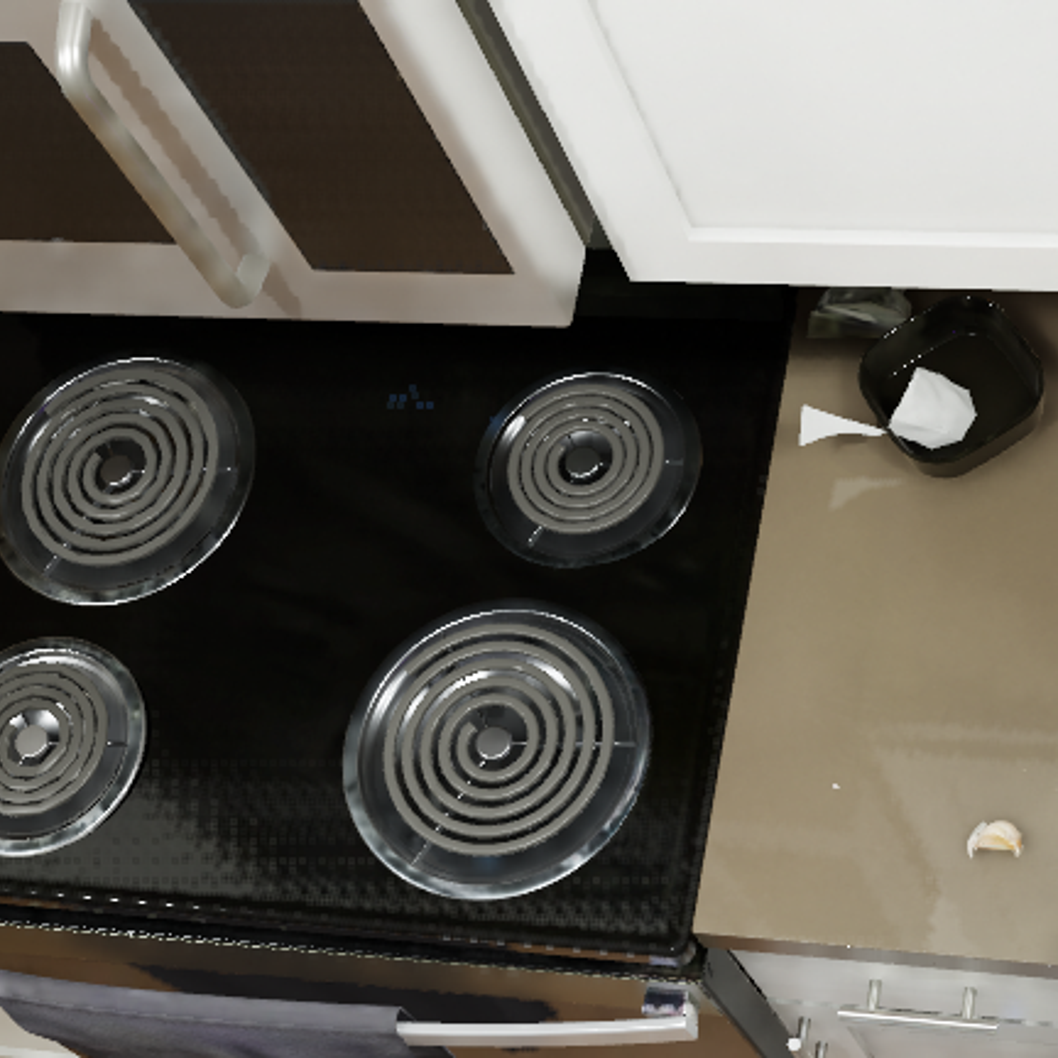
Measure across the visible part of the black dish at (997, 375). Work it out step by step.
Real size: about 13.4 cm
Edges: (886, 431), (1025, 339)
Size in the image = sqrt((1025 - 886)^2 + (431 - 339)^2) = 167 px
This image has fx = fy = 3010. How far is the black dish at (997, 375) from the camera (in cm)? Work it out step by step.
Depth = focal length * real size / size in the image = 3010 * 13.4 / 167 = 241.5 cm
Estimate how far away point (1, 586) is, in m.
2.60
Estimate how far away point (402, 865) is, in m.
2.39
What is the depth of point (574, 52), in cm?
178.7
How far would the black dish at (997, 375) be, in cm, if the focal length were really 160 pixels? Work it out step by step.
Depth = focal length * real size / size in the image = 160 * 13.4 / 167 = 12.8 cm
